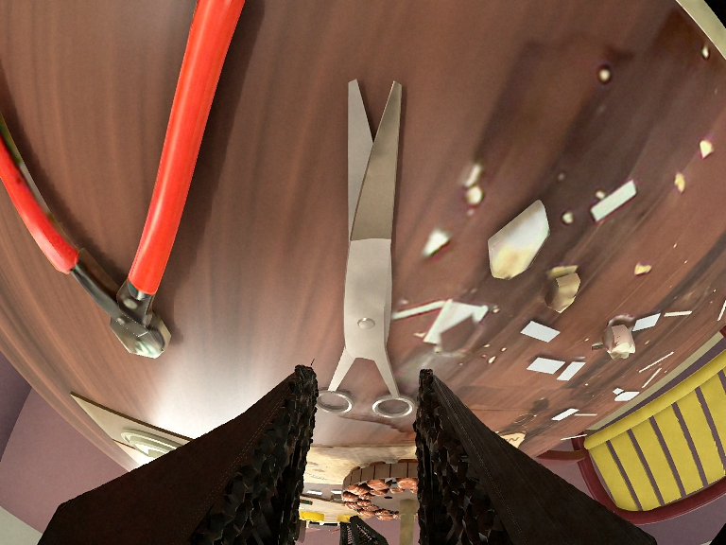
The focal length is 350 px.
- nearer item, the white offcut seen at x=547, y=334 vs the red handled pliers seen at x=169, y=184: The red handled pliers.
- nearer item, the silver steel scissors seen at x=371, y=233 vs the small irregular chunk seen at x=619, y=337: The silver steel scissors.
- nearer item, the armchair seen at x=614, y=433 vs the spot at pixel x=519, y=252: The spot at pixel x=519, y=252.
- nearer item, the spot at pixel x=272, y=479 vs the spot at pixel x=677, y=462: The spot at pixel x=272, y=479.
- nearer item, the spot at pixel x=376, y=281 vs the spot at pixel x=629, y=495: The spot at pixel x=376, y=281.
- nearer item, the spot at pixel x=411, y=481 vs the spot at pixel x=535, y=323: The spot at pixel x=535, y=323.
